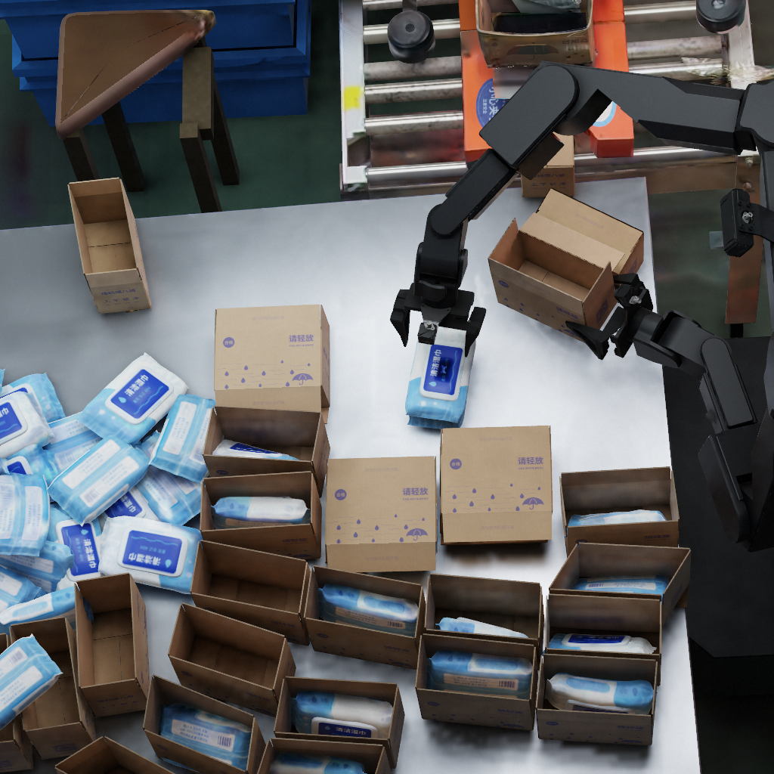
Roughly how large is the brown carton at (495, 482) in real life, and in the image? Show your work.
True size ≈ 19.3 cm
Edge pixels: (494, 427), (497, 544)
Apparent size = √((497 − 494)² + (544 − 427)²) = 117 px
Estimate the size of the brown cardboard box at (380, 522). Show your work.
True size ≈ 18.5 cm
Edge pixels: (380, 457), (380, 572)
Apparent size = 572 − 457 = 115 px
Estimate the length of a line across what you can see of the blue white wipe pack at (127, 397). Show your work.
True size ≈ 10.5 cm
Edge pixels: (111, 381), (154, 425)
Apparent size = √((154 − 111)² + (425 − 381)²) = 62 px
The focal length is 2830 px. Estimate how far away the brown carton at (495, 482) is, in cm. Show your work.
Distance from the camera = focal length × true size ÷ apparent size = 2830 × 19.3 ÷ 117 = 466.8 cm
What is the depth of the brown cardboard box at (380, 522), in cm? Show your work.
Distance from the camera = focal length × true size ÷ apparent size = 2830 × 18.5 ÷ 115 = 455.3 cm
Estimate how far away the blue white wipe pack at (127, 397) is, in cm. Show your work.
Distance from the camera = focal length × true size ÷ apparent size = 2830 × 10.5 ÷ 62 = 479.3 cm
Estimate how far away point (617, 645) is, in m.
4.302
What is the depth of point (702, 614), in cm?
488.7
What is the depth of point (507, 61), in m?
4.681
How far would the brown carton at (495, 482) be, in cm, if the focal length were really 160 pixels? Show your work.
Distance from the camera = focal length × true size ÷ apparent size = 160 × 19.3 ÷ 117 = 26.4 cm
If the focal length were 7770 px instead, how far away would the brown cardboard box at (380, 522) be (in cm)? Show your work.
Distance from the camera = focal length × true size ÷ apparent size = 7770 × 18.5 ÷ 115 = 1250.0 cm
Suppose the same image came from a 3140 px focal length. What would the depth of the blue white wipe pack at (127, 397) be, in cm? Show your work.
Distance from the camera = focal length × true size ÷ apparent size = 3140 × 10.5 ÷ 62 = 531.8 cm
